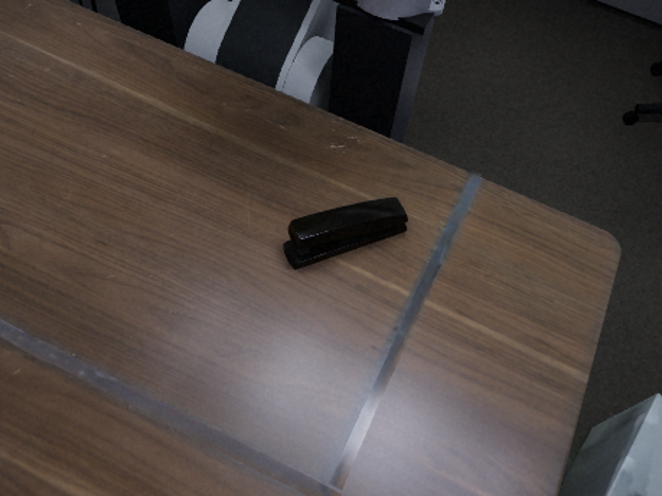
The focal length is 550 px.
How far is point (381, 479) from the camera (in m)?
0.55
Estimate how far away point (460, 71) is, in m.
2.20
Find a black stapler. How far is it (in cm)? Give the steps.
Position in the image: (333, 234)
Endpoints: (284, 248), (403, 208)
Size in pixels = sqrt((403 - 284)**2 + (248 - 208)**2) = 126 px
True size ~ 15.3 cm
Distance = focal length * true size / size in pixels = 550 * 15.3 / 126 = 66.8 cm
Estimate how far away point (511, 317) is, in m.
0.66
